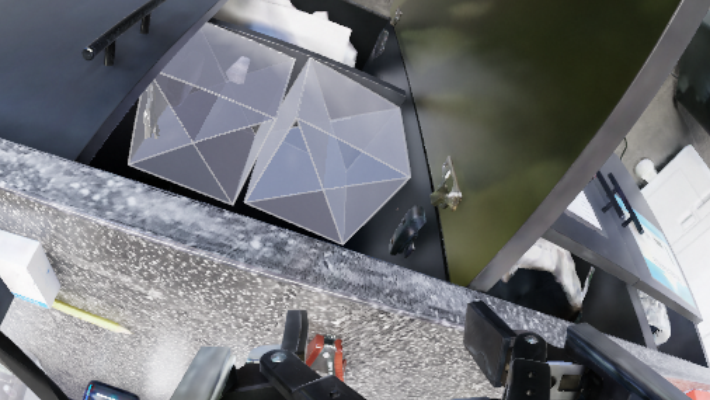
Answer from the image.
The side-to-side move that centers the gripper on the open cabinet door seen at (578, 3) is 13.3 cm to the right.
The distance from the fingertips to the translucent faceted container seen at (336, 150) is 36.7 cm.
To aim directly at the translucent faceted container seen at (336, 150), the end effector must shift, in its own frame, up.
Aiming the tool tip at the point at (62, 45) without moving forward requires 26.6 cm to the left and 18.3 cm up.
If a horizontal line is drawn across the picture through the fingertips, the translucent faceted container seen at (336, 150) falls above it.
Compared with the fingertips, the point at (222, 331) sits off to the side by 9.7 cm to the left.
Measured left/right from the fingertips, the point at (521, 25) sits 12.9 cm to the right.
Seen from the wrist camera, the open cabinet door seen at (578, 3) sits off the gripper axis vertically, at 17.6 cm up.
